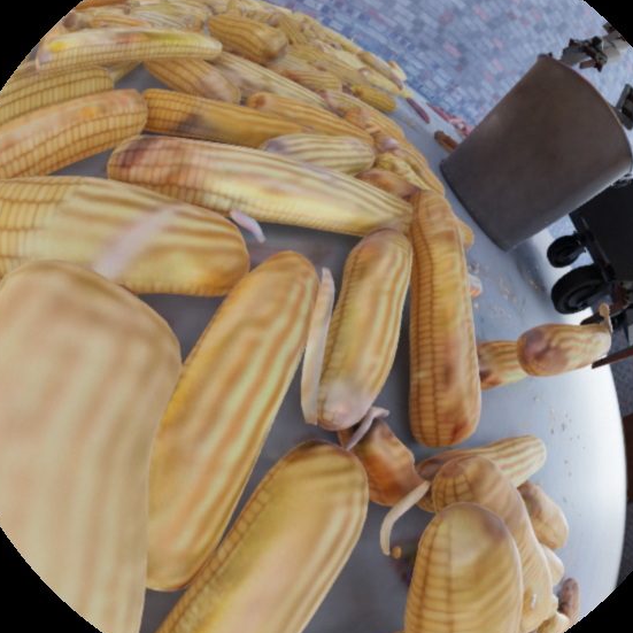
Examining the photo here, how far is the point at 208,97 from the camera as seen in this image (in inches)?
7.26

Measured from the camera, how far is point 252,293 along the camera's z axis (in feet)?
0.348

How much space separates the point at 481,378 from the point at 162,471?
220 millimetres

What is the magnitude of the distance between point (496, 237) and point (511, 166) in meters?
0.148

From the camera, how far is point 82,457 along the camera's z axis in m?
0.032

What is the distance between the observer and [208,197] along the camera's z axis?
13.2 centimetres

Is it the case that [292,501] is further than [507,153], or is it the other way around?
[507,153]

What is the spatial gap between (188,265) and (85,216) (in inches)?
1.88

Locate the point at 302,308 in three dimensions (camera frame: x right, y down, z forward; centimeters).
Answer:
(-0.6, -0.3, 11.7)

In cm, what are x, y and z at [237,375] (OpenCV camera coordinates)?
(-2.7, 2.0, 8.8)

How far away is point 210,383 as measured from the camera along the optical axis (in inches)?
3.28

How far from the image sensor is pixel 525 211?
36.8 centimetres

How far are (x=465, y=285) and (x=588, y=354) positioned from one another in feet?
0.493

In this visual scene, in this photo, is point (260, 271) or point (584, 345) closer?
point (260, 271)

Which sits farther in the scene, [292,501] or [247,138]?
[247,138]

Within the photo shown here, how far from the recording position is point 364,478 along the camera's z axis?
3.68 inches

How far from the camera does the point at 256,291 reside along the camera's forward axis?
0.351ft
